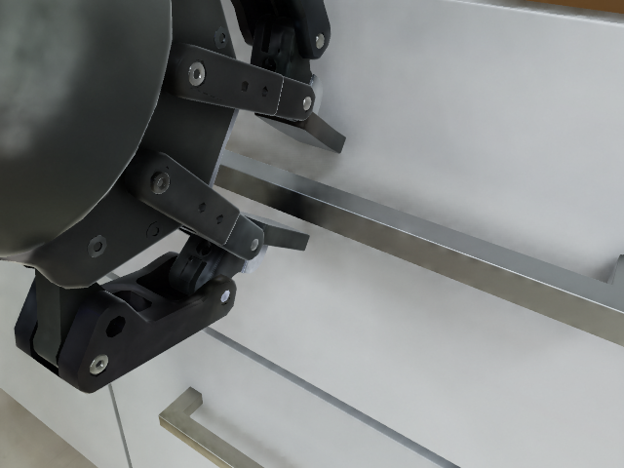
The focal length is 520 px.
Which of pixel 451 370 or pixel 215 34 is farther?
pixel 451 370

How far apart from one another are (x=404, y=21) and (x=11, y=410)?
0.86 meters

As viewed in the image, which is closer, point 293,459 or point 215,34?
point 215,34

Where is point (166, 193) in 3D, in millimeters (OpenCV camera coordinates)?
(-34, -9, 121)

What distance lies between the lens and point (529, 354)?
210 mm

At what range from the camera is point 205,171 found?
139mm

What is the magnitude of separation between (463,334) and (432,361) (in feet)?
0.08

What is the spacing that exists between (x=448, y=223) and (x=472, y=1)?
80mm

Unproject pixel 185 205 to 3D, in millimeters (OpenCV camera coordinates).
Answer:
(-31, -7, 128)

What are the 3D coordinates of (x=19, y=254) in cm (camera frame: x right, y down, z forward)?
(-5.7, 0.4, 10.1)

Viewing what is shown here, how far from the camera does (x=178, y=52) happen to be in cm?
11.2

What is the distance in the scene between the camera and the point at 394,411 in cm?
27.3

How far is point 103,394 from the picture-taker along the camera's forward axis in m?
0.50

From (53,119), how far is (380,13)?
0.14m

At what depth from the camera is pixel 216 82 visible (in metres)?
0.12

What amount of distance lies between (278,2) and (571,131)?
10.1 cm

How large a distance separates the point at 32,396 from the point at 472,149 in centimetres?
65.2

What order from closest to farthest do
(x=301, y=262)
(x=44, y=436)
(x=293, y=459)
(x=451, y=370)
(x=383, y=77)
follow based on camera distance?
(x=383, y=77)
(x=451, y=370)
(x=301, y=262)
(x=293, y=459)
(x=44, y=436)

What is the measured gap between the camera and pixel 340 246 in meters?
0.24

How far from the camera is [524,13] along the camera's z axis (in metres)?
0.16

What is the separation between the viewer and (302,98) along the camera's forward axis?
0.541 ft

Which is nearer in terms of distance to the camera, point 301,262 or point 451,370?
point 451,370

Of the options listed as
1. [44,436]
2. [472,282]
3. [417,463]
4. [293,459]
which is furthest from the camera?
[44,436]
